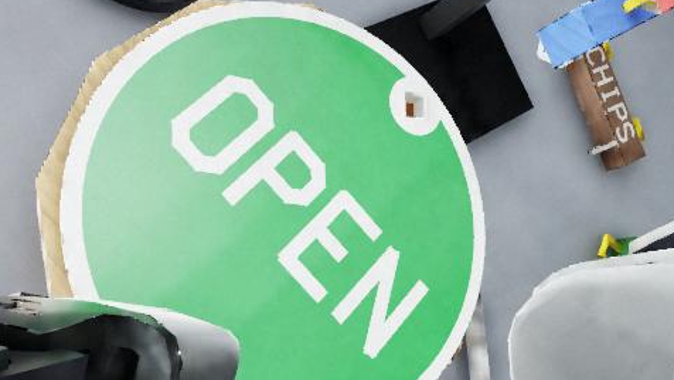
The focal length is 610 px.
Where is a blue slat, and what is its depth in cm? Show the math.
Position in the image: (569, 40)
Opposite edges: (584, 3), (604, 43)
Size in the image = sqrt((604 - 584)**2 + (43 - 3)**2) = 45 px
Actual size ~ 1.4 cm
Depth = focal length * actual size / size in the image = 610 * 1.4 / 45 = 19.0 cm
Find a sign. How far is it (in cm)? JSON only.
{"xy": [228, 183], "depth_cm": 17.8}
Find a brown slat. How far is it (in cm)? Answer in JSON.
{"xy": [593, 73], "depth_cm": 35.3}
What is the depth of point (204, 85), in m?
0.179
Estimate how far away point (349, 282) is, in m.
0.190
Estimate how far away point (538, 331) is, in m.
0.076
